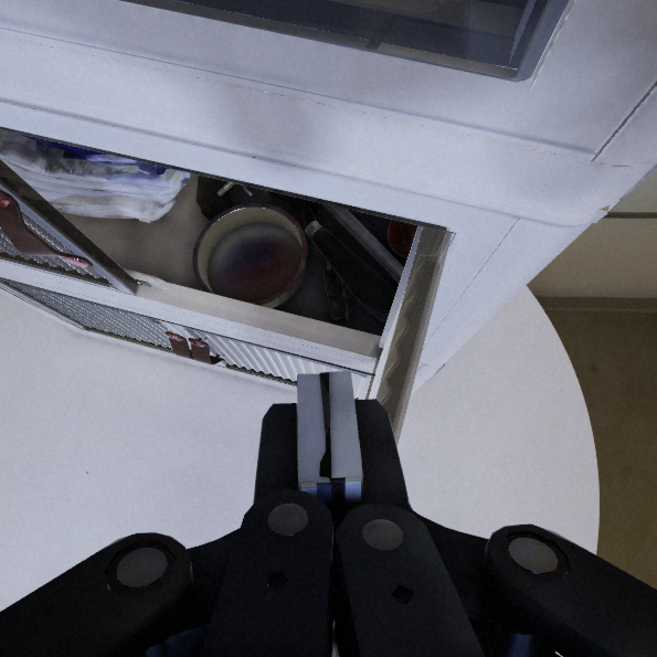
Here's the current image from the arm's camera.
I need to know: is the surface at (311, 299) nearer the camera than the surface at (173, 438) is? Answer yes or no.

Yes.

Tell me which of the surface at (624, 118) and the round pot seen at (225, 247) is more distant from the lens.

The round pot seen at (225, 247) is further.

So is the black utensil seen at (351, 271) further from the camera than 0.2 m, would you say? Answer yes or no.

Yes.

